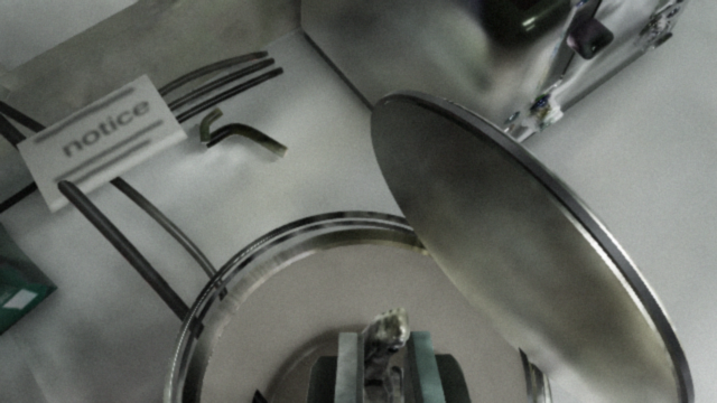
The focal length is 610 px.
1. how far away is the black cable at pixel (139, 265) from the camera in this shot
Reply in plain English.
Looks like 0.342 meters.
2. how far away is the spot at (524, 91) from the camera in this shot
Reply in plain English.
Looks like 0.401 meters.
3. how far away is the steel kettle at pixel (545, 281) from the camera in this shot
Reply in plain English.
Looks like 0.135 meters.
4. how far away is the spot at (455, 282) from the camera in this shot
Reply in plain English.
Looks like 0.202 meters.
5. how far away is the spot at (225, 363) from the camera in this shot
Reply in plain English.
Looks like 0.237 meters.
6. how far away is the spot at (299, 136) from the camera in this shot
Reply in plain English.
Looks like 0.512 meters.
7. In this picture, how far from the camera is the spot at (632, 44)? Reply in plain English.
0.483 meters from the camera.
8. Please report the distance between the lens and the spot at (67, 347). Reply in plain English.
I'd say 0.438 meters.
